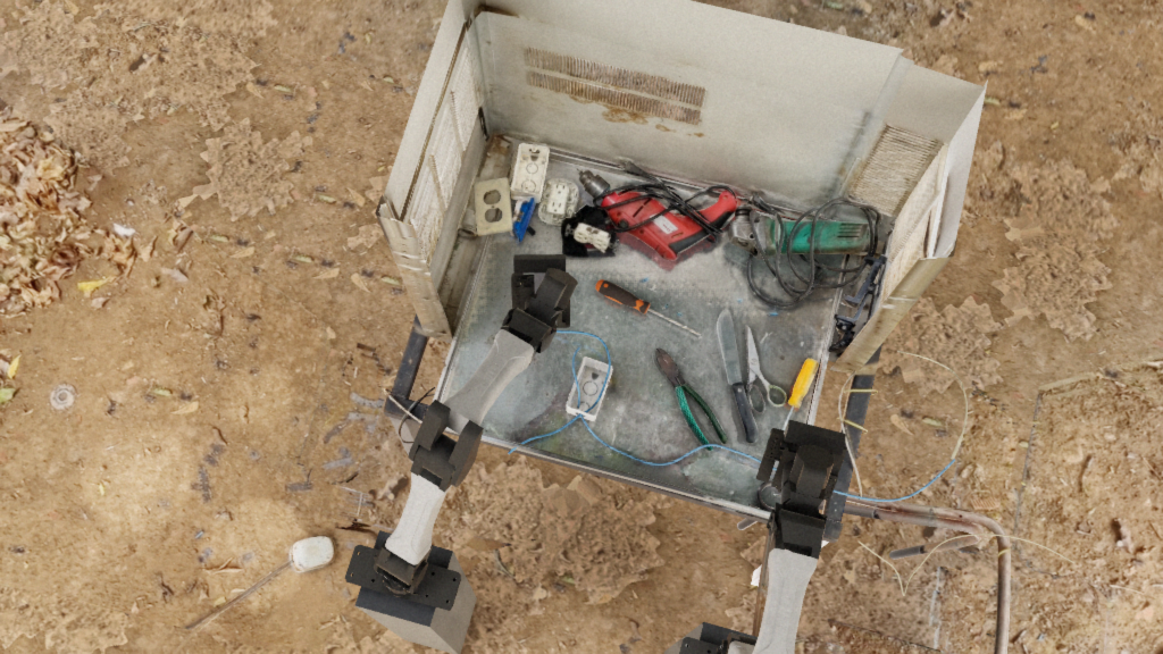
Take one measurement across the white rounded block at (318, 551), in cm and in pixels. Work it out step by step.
Real size ≈ 10.5 cm
Edges: (293, 557), (336, 548)
Apparent size = √((336 - 293)² + (557 - 548)²) = 44 px
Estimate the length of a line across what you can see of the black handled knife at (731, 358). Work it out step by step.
Real size ≈ 26.4 cm
Edges: (721, 312), (751, 443)
Apparent size = √((751 - 721)² + (443 - 312)²) = 134 px
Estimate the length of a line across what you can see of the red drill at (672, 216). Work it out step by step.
Real size ≈ 26.8 cm
Edges: (589, 194), (722, 230)
Apparent size = √((722 - 589)² + (230 - 194)²) = 138 px
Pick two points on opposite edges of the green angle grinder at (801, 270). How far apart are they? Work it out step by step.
Real size ≈ 17.6 cm
Edges: (799, 303), (806, 212)
Apparent size = √((806 - 799)² + (303 - 212)²) = 91 px
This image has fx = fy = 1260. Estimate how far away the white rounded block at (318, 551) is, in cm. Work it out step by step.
Distance from the camera = focal length · real size / apparent size = 1260 · 10.5 / 44 = 300.7 cm
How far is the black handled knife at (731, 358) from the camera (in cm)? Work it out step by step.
Distance from the camera = focal length · real size / apparent size = 1260 · 26.4 / 134 = 248.2 cm
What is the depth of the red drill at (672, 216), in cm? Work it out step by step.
Distance from the camera = focal length · real size / apparent size = 1260 · 26.8 / 138 = 244.7 cm
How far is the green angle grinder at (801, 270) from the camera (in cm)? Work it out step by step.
Distance from the camera = focal length · real size / apparent size = 1260 · 17.6 / 91 = 243.7 cm
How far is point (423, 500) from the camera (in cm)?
202.7
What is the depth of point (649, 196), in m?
2.44
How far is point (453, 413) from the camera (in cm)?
195.7
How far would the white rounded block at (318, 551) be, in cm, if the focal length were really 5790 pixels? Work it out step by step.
Distance from the camera = focal length · real size / apparent size = 5790 · 10.5 / 44 = 1381.7 cm
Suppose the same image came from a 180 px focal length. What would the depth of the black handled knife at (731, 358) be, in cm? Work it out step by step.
Distance from the camera = focal length · real size / apparent size = 180 · 26.4 / 134 = 35.5 cm
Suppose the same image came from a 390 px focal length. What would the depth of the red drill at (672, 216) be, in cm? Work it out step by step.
Distance from the camera = focal length · real size / apparent size = 390 · 26.8 / 138 = 75.7 cm
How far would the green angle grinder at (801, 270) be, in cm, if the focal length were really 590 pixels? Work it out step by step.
Distance from the camera = focal length · real size / apparent size = 590 · 17.6 / 91 = 114.1 cm
